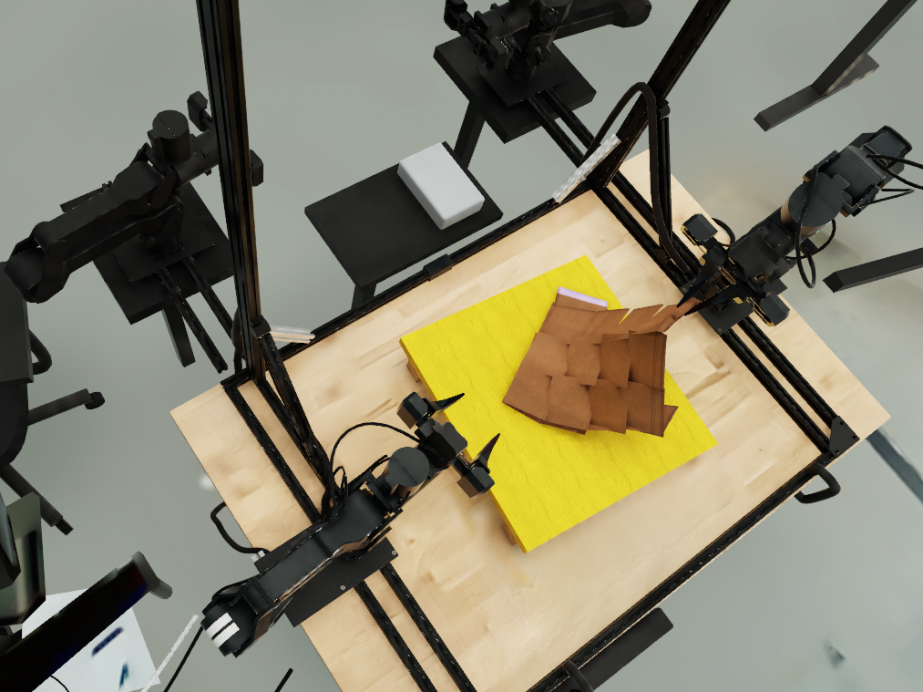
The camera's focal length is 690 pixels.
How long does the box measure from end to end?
About 0.6 feet.
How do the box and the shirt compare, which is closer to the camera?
The shirt.
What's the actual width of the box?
About 0.4 feet.
